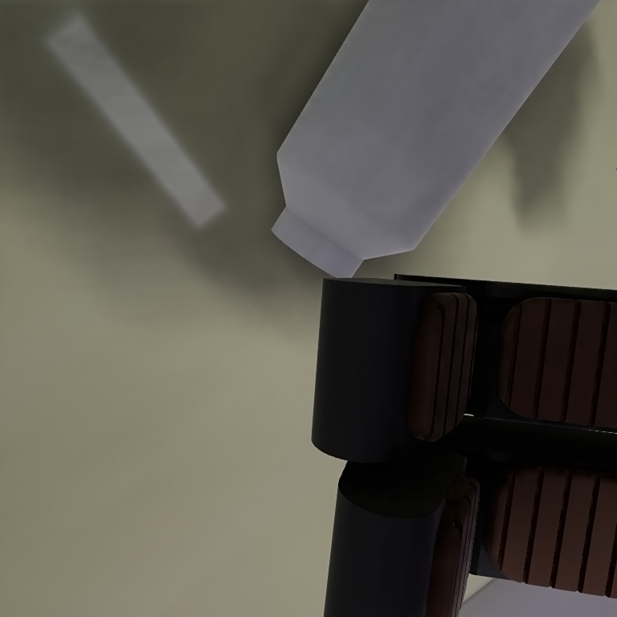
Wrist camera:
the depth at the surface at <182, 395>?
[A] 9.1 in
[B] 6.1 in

[B] 6.1 in

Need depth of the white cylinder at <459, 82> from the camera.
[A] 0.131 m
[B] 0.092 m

[B] 0.092 m

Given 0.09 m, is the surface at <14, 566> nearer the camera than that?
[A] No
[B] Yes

[A] No

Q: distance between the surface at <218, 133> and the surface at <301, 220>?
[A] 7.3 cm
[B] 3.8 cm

[B] 3.8 cm

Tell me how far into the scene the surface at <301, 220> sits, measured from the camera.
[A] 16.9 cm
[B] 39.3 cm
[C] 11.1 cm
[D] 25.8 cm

[C] 11.1 cm

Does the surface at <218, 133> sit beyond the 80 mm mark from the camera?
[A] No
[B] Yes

[B] Yes

